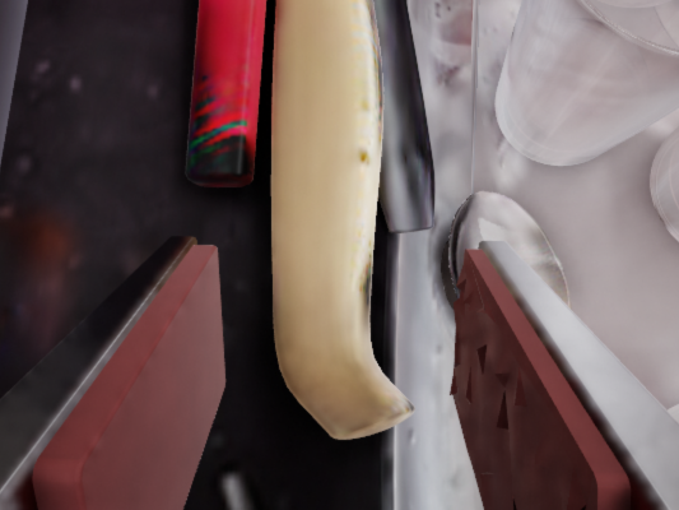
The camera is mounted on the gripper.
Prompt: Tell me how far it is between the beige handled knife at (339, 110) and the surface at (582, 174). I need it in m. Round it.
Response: about 0.17 meters

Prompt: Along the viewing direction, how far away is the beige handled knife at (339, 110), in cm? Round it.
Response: about 9 centimeters

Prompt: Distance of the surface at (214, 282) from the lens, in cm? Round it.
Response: about 7 centimeters

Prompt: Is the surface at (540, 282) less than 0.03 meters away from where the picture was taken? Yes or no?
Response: no

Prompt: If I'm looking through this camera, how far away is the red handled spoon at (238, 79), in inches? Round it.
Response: about 4 inches

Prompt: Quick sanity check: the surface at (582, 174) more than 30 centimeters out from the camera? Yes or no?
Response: no

